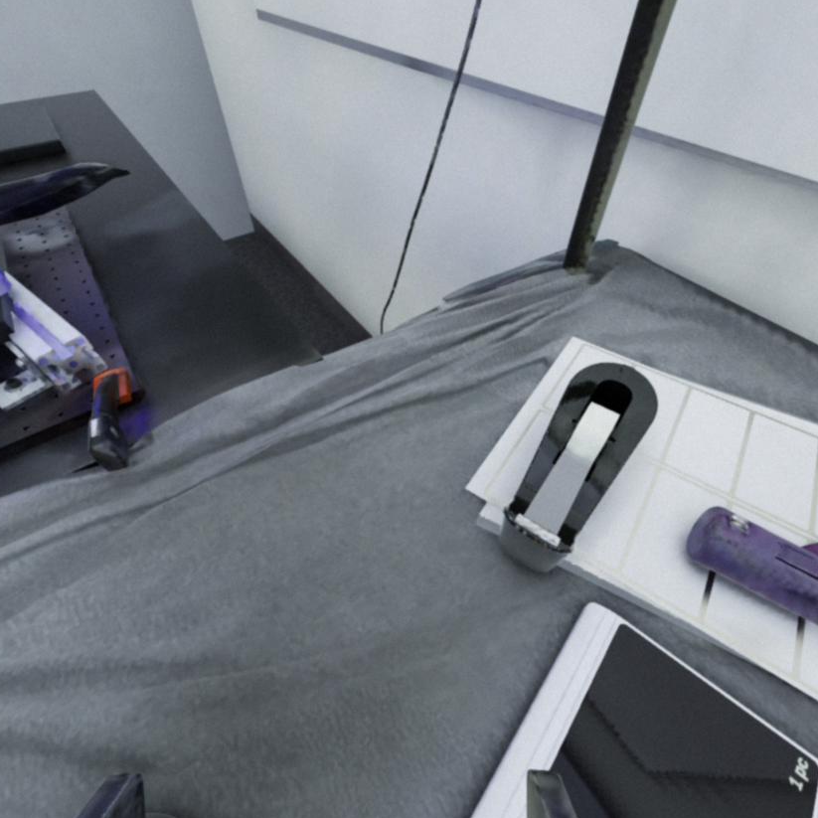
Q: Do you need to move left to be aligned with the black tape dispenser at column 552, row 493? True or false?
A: False
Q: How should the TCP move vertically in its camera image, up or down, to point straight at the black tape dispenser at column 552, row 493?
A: up
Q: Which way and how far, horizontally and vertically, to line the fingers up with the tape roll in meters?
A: 0.136 to the right, then 0.065 up
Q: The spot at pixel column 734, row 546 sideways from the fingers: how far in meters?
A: 0.212 to the right
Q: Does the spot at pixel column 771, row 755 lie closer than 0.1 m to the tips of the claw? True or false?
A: False
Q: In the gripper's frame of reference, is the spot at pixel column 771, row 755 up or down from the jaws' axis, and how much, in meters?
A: 0.087 down
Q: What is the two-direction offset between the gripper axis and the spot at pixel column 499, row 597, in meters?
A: 0.076 to the right, then 0.042 down
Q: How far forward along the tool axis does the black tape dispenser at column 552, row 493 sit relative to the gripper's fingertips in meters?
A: 0.143
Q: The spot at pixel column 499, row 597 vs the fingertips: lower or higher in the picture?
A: Higher
